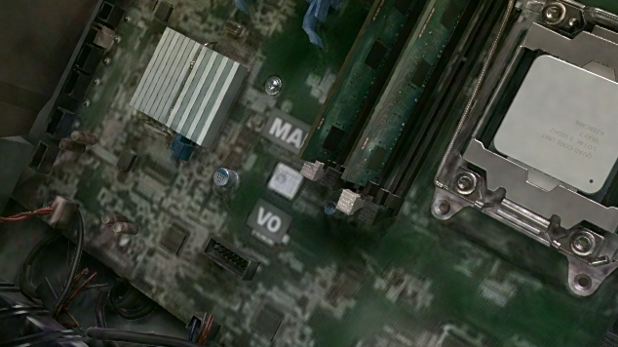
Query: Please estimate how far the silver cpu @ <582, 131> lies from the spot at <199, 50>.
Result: 6.6 inches
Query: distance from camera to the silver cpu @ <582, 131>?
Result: 11.1 inches
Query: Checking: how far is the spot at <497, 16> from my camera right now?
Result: 12.1 inches
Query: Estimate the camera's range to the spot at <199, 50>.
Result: 14.1 inches
